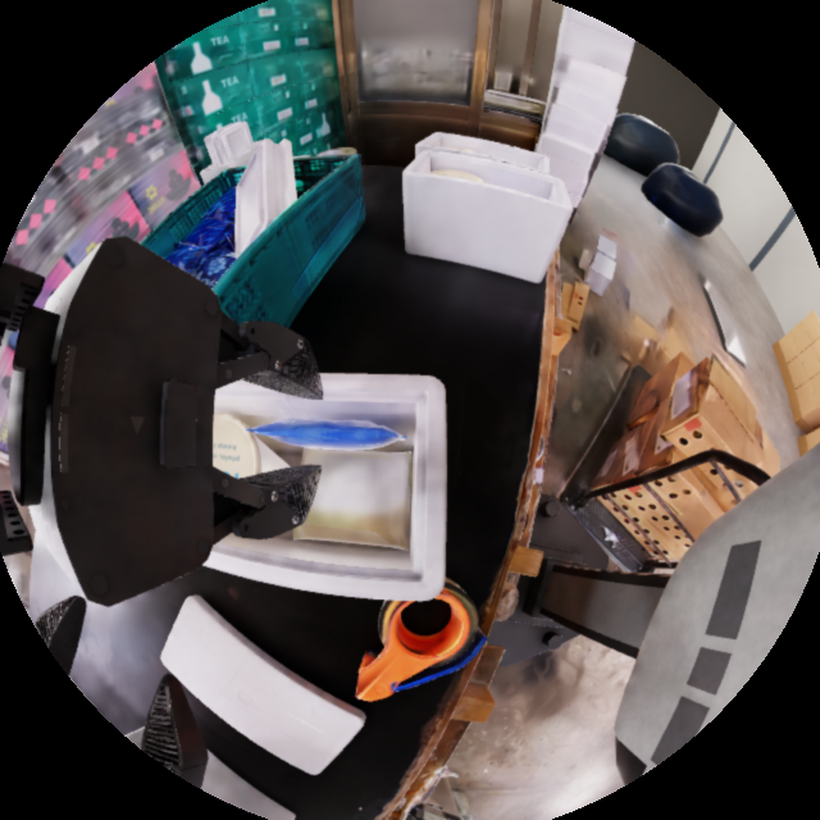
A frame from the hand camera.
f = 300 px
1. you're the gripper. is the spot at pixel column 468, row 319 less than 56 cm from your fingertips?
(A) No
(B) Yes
(B) Yes
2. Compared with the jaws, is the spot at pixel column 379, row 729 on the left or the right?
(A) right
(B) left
(A) right
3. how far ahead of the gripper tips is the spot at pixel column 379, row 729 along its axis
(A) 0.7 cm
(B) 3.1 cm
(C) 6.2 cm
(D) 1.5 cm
(C) 6.2 cm
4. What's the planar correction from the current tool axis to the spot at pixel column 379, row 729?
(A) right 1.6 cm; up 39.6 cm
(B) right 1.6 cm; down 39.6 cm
(B) right 1.6 cm; down 39.6 cm
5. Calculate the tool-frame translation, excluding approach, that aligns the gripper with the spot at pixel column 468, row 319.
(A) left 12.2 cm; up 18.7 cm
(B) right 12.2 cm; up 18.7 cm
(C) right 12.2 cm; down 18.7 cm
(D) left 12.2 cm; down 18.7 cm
(B) right 12.2 cm; up 18.7 cm
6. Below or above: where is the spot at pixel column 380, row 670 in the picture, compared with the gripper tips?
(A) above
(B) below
(B) below
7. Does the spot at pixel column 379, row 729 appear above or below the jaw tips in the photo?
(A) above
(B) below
(B) below
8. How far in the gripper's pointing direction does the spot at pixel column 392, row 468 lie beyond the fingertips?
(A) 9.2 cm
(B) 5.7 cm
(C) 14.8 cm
(A) 9.2 cm
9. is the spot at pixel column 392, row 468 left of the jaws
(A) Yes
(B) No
(B) No
